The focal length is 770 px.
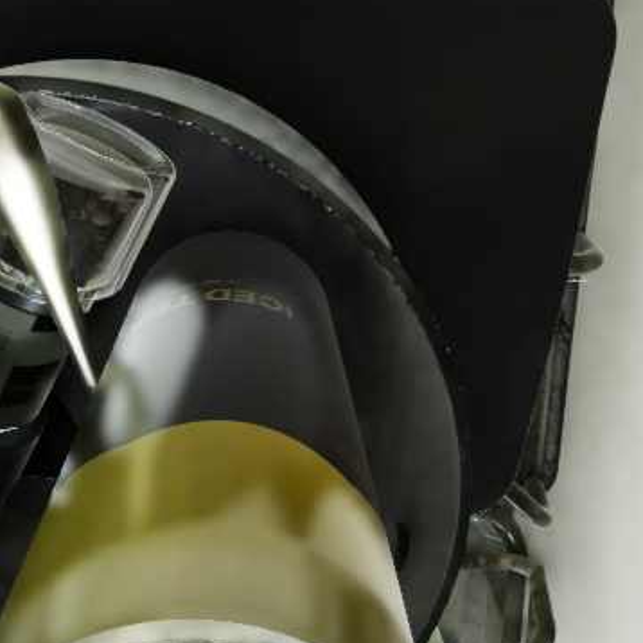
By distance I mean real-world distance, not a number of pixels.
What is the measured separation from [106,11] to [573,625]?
309mm

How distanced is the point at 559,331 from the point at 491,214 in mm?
91

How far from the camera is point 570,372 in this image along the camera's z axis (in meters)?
0.307

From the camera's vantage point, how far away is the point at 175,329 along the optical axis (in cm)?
14.7

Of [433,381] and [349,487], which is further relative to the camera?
[433,381]

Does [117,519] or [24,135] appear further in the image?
[24,135]

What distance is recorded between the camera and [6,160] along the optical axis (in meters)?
0.128

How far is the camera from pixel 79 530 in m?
0.097

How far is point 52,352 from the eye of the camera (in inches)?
7.55

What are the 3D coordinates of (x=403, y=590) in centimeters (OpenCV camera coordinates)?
(1.7, 5.9, 18.2)

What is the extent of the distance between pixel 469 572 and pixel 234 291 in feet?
0.789

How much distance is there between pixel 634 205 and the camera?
283 millimetres

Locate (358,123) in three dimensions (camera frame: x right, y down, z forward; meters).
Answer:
(0.010, -0.055, 0.208)

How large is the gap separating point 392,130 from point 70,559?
151 mm

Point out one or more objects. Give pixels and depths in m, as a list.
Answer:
- grate (543, 620): 0.314 m

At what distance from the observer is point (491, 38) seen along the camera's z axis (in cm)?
20.4

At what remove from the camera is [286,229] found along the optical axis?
0.217 m
